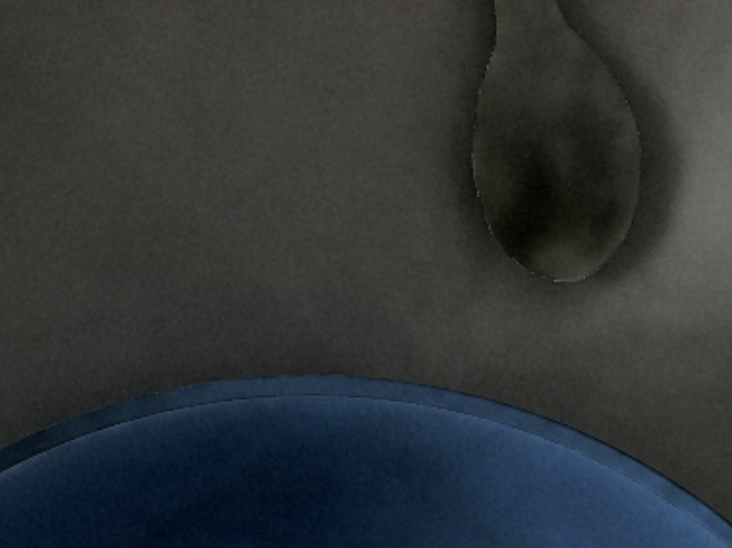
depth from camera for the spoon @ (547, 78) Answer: 26.6 centimeters, roughly.
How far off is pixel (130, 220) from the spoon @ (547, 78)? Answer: Roughly 7.3 centimeters.
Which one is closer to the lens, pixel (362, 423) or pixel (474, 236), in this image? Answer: Pixel (362, 423).
